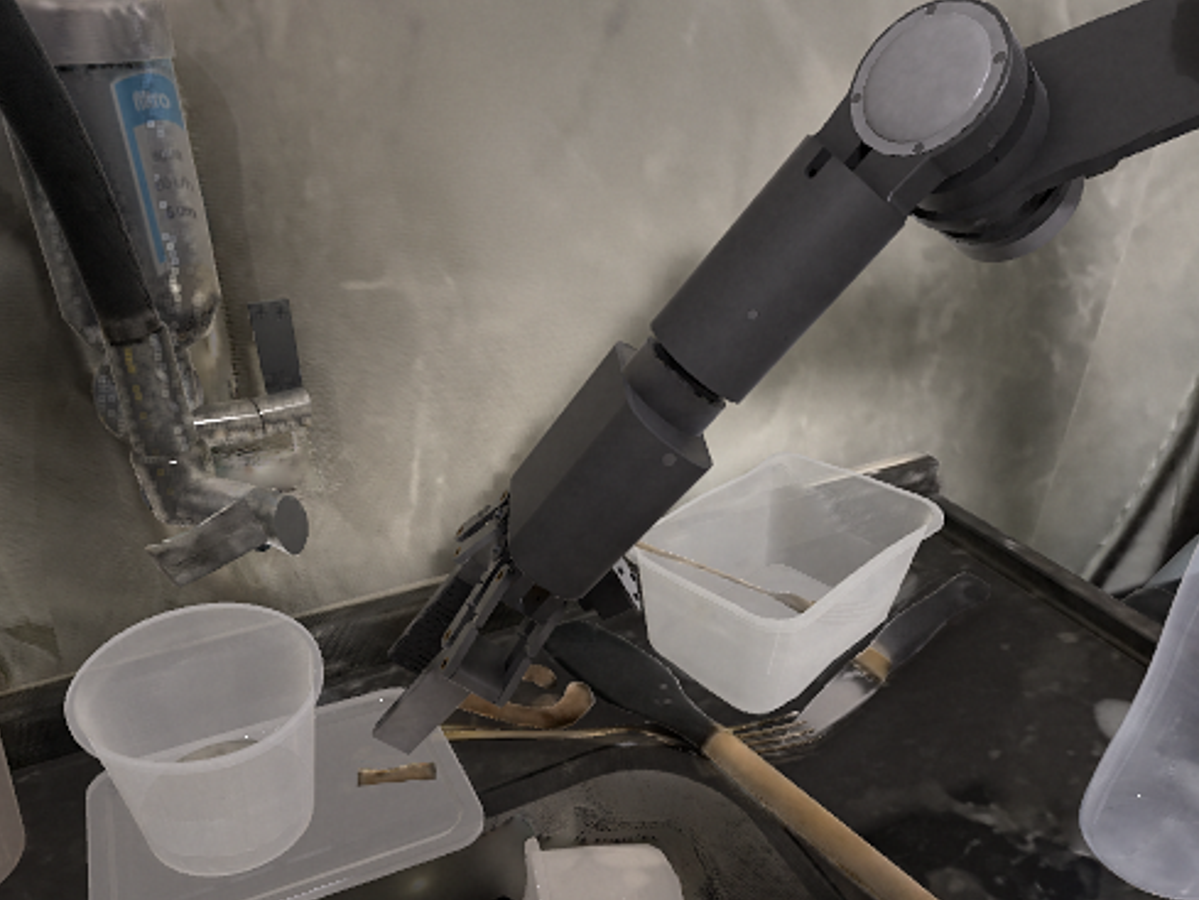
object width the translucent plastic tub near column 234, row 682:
0.10 meters
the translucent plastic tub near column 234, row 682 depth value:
0.49 meters
